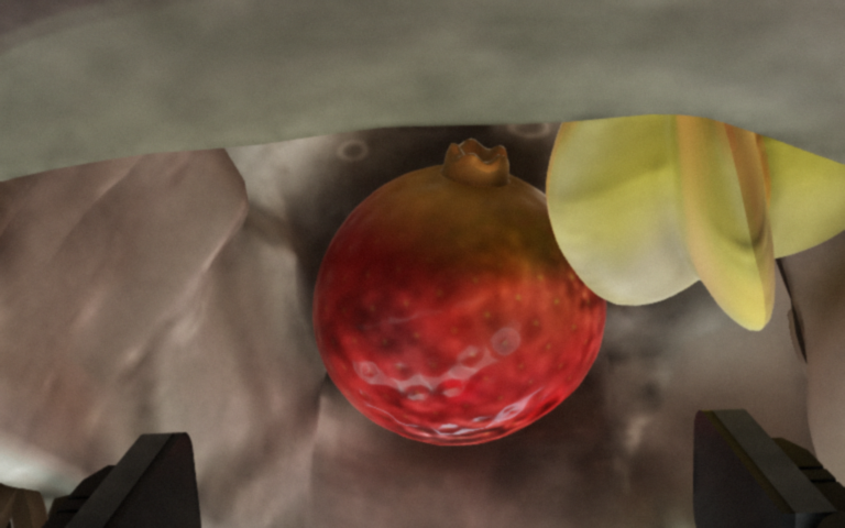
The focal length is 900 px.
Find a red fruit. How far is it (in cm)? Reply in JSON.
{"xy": [453, 287], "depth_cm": 20.0}
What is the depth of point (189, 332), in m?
0.20
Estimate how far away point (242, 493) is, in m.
0.22
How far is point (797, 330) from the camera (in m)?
0.21
